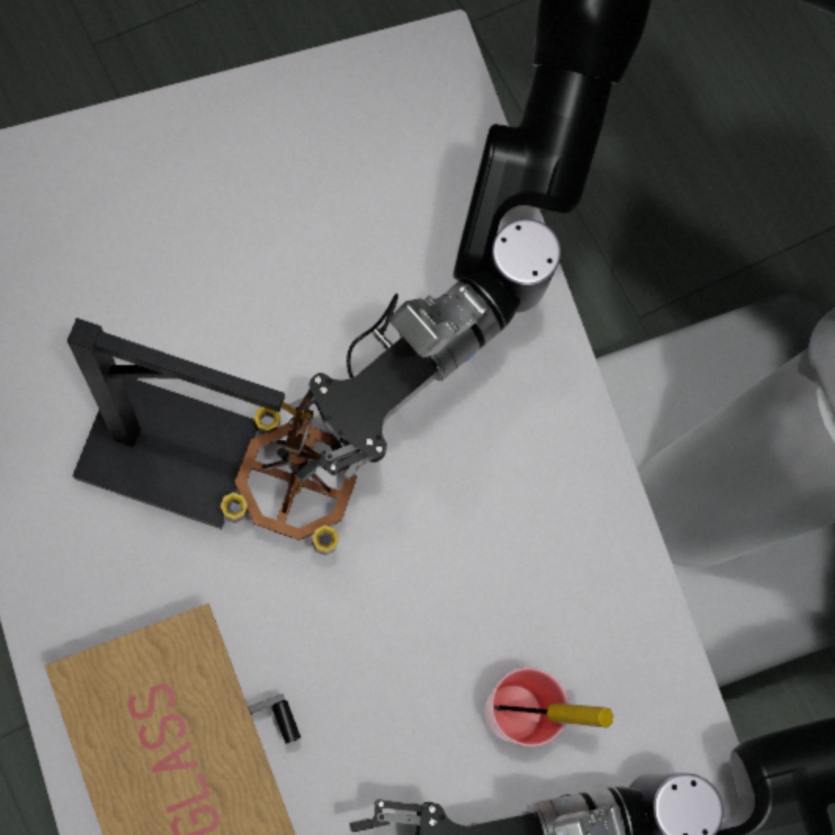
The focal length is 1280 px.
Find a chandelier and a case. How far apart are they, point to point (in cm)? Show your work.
Chandelier: at (243, 500), depth ≈ 116.1 cm
Case: at (141, 773), depth ≈ 105.5 cm
Gap across the image ≈ 23.6 cm
Depth gap = 116.1 - 105.5 = 10.6 cm
Distance = sqrt(gap across the image^2 + depth gap^2) = sqrt(23.6^2 + 10.6^2) = 25.9 cm
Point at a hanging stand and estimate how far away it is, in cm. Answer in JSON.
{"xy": [177, 433], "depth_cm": 122.7}
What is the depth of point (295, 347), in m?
1.264
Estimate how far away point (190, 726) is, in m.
1.064
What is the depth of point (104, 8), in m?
2.176
